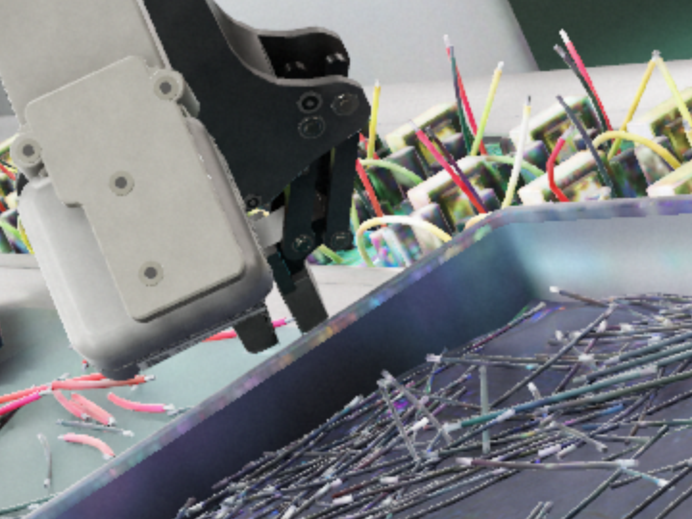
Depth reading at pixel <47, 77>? roughly 0.573 meters
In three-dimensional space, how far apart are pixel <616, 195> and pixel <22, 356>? roughly 0.214 meters
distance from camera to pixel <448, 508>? roughly 0.579 meters
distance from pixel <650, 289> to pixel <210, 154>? roughly 0.131 meters
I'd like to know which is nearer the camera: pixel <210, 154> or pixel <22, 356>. pixel <210, 154>
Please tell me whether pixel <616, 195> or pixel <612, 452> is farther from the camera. pixel <616, 195>
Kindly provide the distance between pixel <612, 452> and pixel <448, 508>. roughly 0.036 meters
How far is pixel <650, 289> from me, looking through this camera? roughly 0.649 meters
